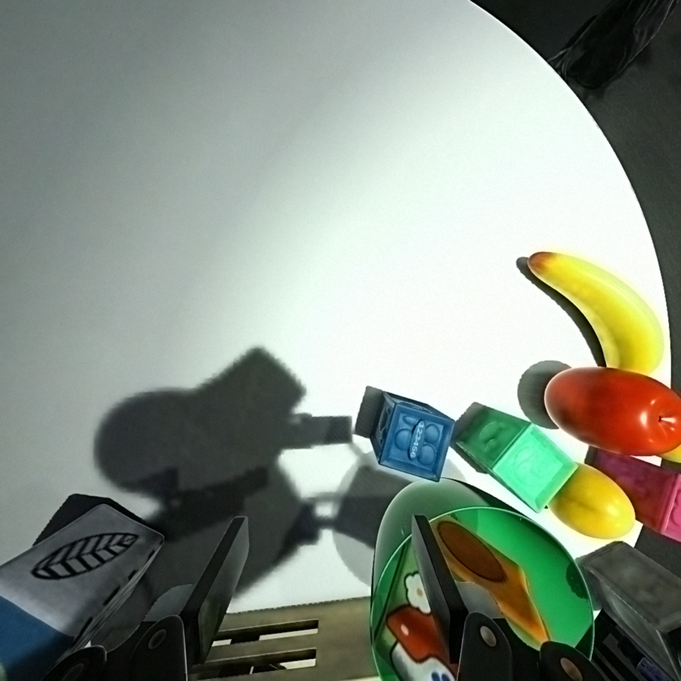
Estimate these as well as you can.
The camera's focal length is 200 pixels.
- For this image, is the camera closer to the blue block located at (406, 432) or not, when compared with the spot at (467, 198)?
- Yes.
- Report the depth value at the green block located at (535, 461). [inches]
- That's 6.7 inches.
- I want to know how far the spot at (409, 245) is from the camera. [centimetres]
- Roughly 23.2 centimetres.
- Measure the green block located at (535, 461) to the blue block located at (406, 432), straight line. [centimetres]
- About 11.3 centimetres, straight-line.
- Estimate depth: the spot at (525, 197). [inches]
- 9.3 inches from the camera.
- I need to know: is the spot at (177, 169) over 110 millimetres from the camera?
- Yes.
